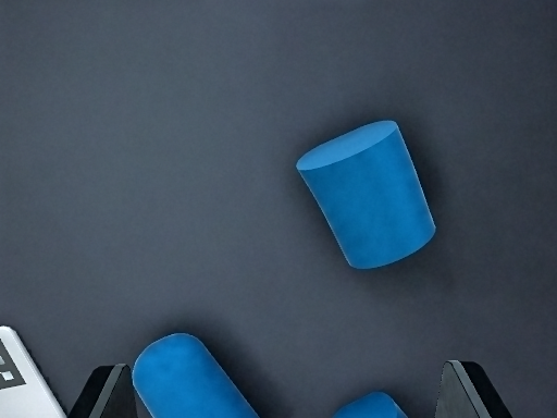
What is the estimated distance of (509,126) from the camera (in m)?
0.128

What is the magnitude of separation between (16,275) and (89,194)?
4.2 centimetres

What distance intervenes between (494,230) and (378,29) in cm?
7.2

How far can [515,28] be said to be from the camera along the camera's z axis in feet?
0.387

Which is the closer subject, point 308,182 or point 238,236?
point 308,182

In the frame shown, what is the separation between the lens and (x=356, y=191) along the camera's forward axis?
0.114 m

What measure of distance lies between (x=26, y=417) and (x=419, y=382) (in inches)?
5.91

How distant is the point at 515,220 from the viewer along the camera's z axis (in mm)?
139

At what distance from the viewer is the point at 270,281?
149mm

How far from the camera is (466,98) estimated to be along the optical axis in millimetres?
125

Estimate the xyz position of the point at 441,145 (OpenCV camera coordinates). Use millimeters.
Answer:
(48, -19, 130)

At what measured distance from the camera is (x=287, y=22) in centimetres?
11.9

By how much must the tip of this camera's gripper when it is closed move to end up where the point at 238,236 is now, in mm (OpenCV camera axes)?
(-14, -27, 47)

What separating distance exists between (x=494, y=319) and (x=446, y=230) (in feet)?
0.130

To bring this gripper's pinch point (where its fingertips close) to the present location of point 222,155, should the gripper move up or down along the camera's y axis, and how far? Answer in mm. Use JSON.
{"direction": "up", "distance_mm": 52}

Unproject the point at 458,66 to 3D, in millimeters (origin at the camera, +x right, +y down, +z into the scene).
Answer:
(49, -39, 122)

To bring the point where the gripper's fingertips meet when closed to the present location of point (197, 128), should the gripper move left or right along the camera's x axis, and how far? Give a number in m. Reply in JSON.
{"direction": "left", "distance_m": 0.025}

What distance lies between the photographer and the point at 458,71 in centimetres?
12.2

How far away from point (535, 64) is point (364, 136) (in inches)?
2.01

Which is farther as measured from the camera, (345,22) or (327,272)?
(327,272)

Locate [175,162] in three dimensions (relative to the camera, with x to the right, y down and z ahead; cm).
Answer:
(-3.1, -1.4, 13.4)

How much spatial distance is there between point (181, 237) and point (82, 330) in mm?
53

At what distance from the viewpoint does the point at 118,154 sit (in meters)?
0.134

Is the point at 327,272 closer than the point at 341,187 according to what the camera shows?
No

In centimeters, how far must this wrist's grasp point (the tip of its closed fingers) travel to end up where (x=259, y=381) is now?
7.5
